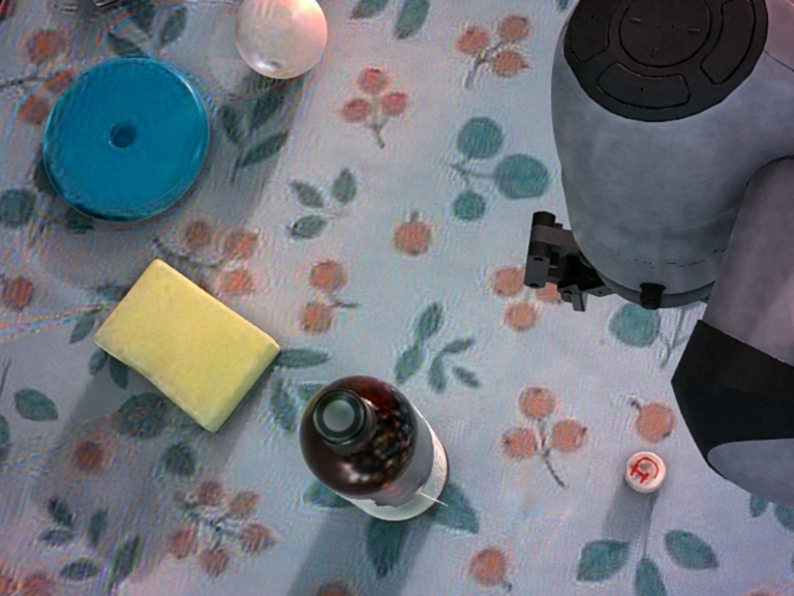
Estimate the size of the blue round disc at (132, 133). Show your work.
Actual size ≈ 11.8 cm
Edge pixels: (65, 201), (187, 79)
Size in pixels = sqrt((187 - 65)^2 + (201 - 79)^2) = 173 px
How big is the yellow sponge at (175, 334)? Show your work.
Actual size ≈ 10.3 cm
Edge pixels: (126, 295), (250, 393)
Size in pixels = sqrt((250 - 126)^2 + (393 - 295)^2) = 158 px
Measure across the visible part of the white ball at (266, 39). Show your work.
Actual size ≈ 6.1 cm
Edge pixels: (234, 39), (326, 39)
Size in pixels = 326 - 234 = 92 px
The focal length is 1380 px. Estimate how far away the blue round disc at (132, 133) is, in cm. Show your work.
Depth = focal length * actual size / size in pixels = 1380 * 11.8 / 173 = 94.1 cm
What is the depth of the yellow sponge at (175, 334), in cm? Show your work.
Depth = focal length * actual size / size in pixels = 1380 * 10.3 / 158 = 90.0 cm
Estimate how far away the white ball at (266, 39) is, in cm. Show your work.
Depth = focal length * actual size / size in pixels = 1380 * 6.1 / 92 = 91.5 cm
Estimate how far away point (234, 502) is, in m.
0.878
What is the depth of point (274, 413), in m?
0.889
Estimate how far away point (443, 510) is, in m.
0.854
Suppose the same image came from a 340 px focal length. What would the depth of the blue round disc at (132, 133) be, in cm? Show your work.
Depth = focal length * actual size / size in pixels = 340 * 11.8 / 173 = 23.2 cm
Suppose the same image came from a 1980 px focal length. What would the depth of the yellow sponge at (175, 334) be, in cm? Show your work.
Depth = focal length * actual size / size in pixels = 1980 * 10.3 / 158 = 129.1 cm
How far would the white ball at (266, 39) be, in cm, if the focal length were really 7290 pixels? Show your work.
Depth = focal length * actual size / size in pixels = 7290 * 6.1 / 92 = 483.4 cm
